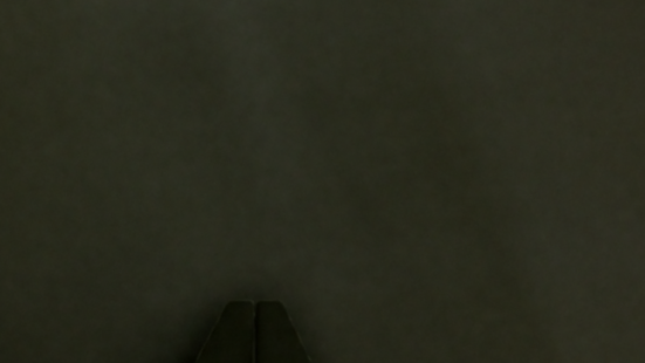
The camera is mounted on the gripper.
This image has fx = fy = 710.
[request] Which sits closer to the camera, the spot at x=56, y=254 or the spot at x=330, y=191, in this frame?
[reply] The spot at x=56, y=254.
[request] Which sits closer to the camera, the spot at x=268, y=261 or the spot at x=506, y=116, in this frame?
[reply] The spot at x=268, y=261.
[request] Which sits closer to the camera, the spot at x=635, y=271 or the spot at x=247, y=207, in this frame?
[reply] The spot at x=247, y=207.
